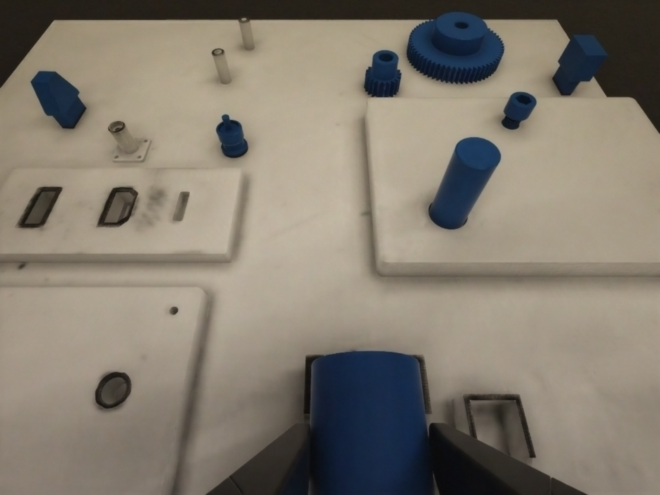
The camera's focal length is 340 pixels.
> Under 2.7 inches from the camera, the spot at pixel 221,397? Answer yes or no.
no
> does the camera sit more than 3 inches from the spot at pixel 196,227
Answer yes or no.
yes
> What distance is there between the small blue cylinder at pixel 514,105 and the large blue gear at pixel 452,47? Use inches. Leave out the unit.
3.0
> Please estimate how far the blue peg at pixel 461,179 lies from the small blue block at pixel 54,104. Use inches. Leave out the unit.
8.4
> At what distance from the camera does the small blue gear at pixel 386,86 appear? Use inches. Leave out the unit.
8.2
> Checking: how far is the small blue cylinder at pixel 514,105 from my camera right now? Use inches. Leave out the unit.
6.6
